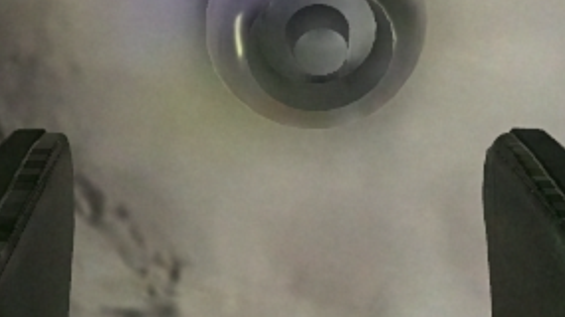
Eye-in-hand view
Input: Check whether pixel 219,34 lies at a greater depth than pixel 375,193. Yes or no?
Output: No.
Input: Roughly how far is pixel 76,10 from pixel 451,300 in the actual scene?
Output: Approximately 8.9 cm.
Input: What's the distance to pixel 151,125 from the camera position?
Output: Approximately 17.9 cm.
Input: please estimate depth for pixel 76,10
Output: Approximately 16.6 cm.
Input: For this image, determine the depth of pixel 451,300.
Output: Approximately 20.4 cm.
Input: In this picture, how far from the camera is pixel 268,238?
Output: Approximately 19.4 cm.
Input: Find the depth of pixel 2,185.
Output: Approximately 11.9 cm.
